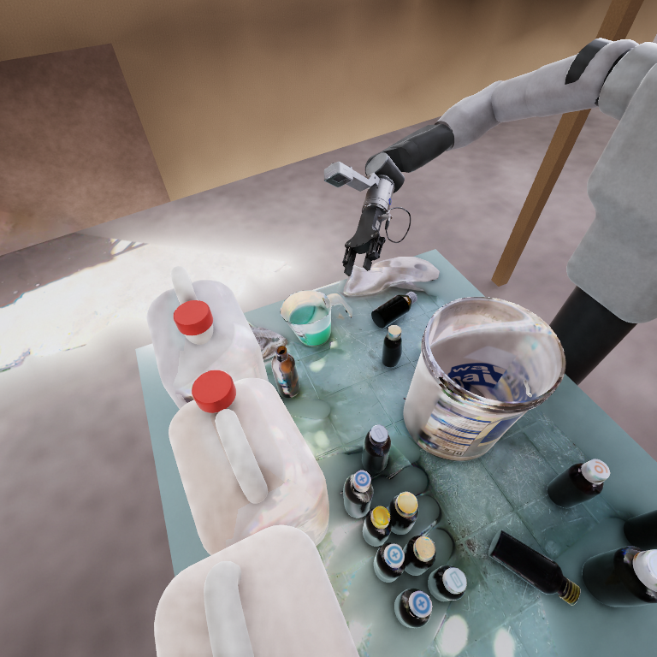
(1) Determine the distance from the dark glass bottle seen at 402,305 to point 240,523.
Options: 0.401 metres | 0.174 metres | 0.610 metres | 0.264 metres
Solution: 0.610 metres
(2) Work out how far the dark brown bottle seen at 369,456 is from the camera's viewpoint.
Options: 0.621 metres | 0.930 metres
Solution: 0.621 metres
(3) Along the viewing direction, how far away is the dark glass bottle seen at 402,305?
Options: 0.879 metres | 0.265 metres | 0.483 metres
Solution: 0.879 metres
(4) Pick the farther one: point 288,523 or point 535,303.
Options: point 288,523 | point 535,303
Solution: point 535,303
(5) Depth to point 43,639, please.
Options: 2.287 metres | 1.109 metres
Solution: 1.109 metres
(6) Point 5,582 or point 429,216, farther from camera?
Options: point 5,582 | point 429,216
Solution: point 429,216
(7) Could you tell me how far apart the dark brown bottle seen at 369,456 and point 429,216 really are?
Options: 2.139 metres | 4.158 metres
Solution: 2.139 metres
